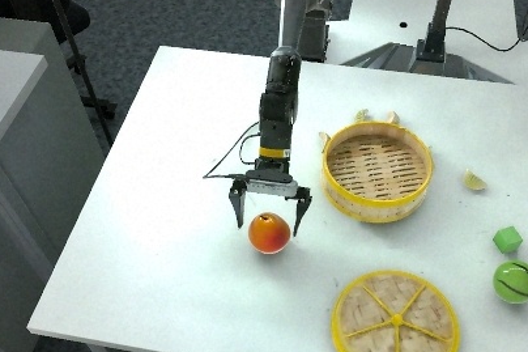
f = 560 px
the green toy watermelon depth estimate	0.957 m
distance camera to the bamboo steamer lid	0.943 m
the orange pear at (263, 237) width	0.076 m
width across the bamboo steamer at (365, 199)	0.219 m
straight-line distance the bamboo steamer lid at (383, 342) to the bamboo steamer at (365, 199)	0.274 m
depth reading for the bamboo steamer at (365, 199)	1.069 m
